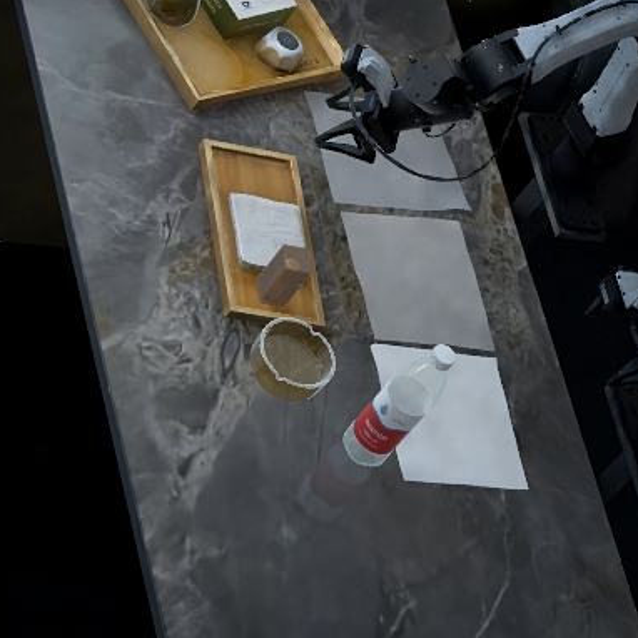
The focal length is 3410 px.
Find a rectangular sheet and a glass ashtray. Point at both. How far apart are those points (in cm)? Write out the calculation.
Rectangular sheet: at (391, 271), depth ~ 458.2 cm
Glass ashtray: at (274, 363), depth ~ 436.8 cm
Offset in the image plane ~ 19.2 cm
Depth offset = 458.2 - 436.8 = 21.4 cm
Total distance = sqrt(offset in the image plane**2 + depth offset**2) = sqrt(19.2**2 + 21.4**2) = 28.8 cm
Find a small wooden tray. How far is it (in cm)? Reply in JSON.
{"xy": [237, 172], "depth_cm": 455.2}
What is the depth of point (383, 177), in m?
4.683
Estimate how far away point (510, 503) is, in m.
4.427
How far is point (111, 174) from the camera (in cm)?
446.0
